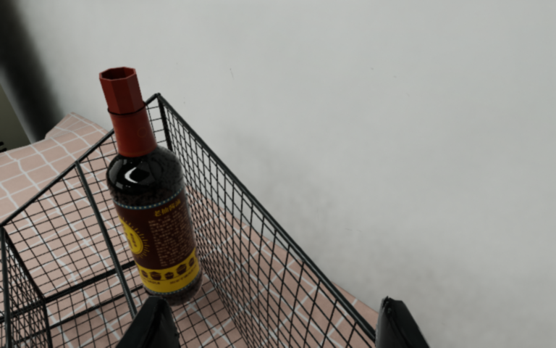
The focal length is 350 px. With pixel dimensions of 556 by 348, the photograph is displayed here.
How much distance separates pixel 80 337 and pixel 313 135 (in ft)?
1.08

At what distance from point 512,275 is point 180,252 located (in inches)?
10.93

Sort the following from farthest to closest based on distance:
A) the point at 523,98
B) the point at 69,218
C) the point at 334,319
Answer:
the point at 69,218
the point at 334,319
the point at 523,98

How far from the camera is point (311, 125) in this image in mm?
343

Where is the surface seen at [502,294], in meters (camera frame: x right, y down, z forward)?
(0.183, 0.098, 0.289)

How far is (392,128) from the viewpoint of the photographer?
0.940 feet

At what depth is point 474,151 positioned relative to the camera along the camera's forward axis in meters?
0.25

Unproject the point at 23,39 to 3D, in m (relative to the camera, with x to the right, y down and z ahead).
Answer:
(-0.588, -0.310, 0.818)

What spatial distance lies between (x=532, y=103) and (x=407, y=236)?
0.508 feet

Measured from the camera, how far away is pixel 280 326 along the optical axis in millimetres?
393

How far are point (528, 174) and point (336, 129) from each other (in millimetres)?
150

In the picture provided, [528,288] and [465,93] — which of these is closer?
[465,93]

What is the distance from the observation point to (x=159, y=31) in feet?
1.45

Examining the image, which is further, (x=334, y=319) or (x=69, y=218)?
(x=69, y=218)

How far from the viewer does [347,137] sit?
320mm

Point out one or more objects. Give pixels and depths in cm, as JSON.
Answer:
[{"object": "black wire rack", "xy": [284, 234], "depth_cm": 18.8}, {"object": "seasoning bottle", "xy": [167, 272], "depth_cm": 33.1}]

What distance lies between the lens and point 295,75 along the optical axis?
32.8 cm

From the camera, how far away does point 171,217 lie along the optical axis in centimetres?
29.9
